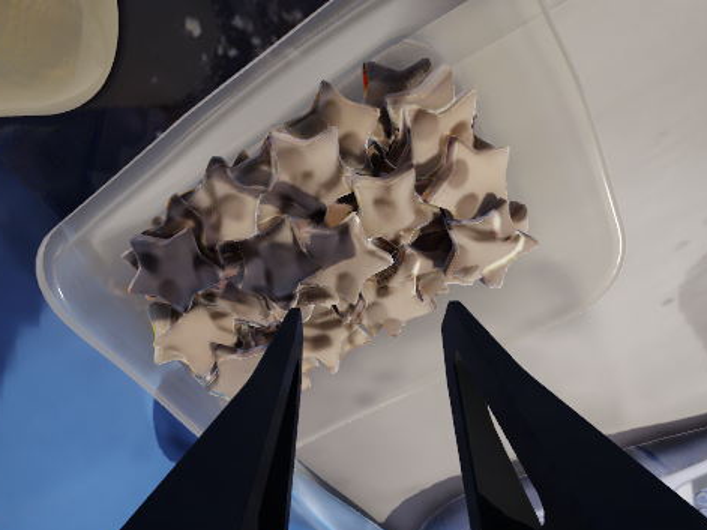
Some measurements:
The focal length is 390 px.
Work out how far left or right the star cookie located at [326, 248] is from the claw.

1.5 centimeters left

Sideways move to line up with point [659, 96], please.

11.7 centimeters right

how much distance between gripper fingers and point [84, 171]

15.7 centimeters

